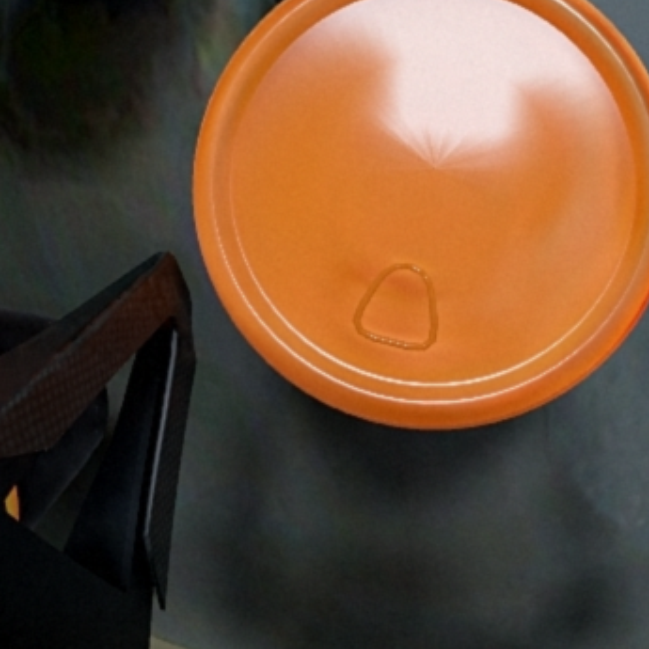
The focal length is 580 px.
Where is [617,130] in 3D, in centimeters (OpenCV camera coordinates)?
(4.4, -2.8, 7.6)

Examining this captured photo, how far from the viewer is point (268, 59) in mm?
84

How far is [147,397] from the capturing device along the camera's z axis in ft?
0.334

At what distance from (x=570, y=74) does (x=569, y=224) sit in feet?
0.078

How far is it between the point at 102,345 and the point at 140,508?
0.031 meters

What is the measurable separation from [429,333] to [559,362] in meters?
0.019

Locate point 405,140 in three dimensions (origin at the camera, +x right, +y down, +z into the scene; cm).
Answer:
(1.1, -2.7, 8.1)

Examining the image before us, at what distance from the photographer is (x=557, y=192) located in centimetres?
7.8

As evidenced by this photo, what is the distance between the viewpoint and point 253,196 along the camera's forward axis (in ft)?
0.279

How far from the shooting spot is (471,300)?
0.080 meters

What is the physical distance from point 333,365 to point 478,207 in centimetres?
3.1

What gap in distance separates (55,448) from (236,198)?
0.367ft

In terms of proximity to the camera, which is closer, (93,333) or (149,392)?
(93,333)

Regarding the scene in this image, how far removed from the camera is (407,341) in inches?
3.24

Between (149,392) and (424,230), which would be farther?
(149,392)

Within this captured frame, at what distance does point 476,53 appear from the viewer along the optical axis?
78mm

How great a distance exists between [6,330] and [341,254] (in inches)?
4.79

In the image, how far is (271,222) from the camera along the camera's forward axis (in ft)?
0.278

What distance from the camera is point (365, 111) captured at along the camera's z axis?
0.081 meters

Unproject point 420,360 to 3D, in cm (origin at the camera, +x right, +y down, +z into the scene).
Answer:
(1.3, 0.5, 8.2)
